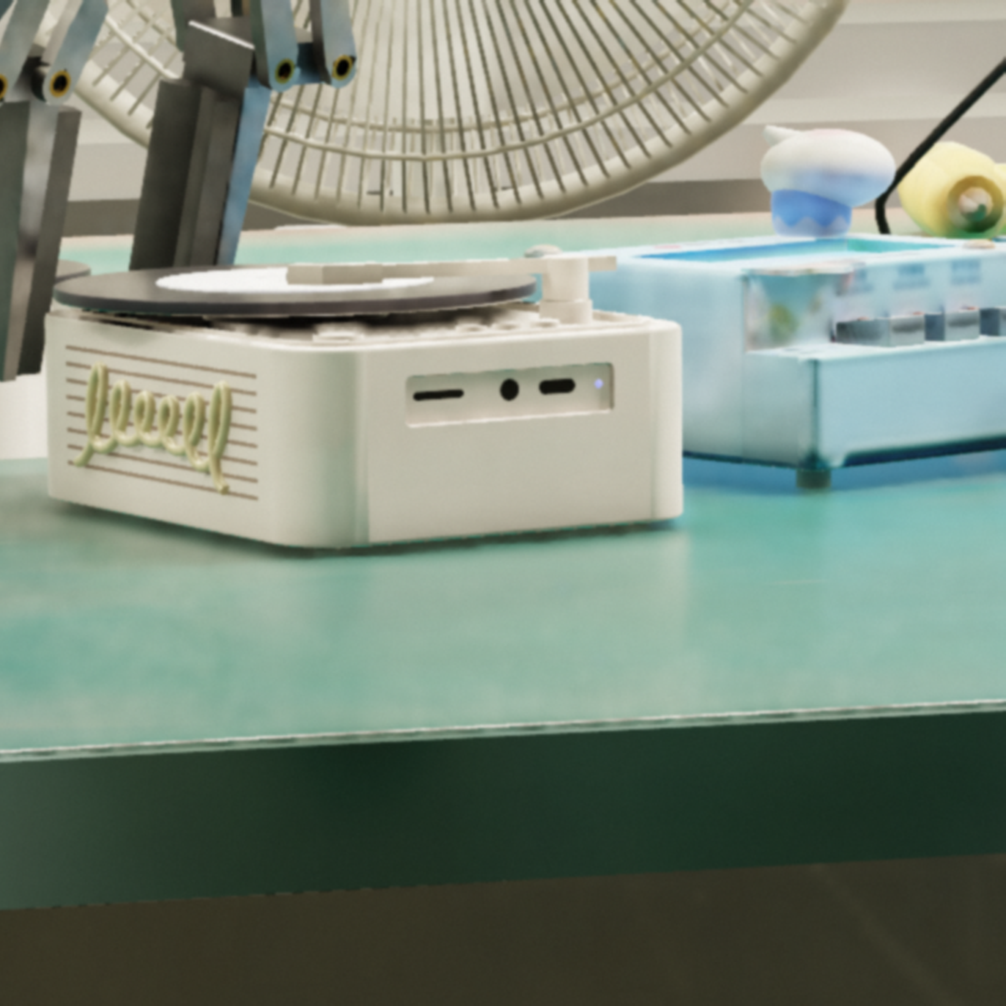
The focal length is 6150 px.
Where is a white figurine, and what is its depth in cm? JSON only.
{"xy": [833, 170], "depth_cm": 144.9}
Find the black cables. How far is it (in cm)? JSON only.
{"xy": [881, 216], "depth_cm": 162.4}
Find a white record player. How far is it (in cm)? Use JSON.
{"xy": [418, 440], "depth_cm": 125.8}
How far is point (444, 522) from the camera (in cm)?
126.3
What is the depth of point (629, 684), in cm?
107.0
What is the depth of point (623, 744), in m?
1.03
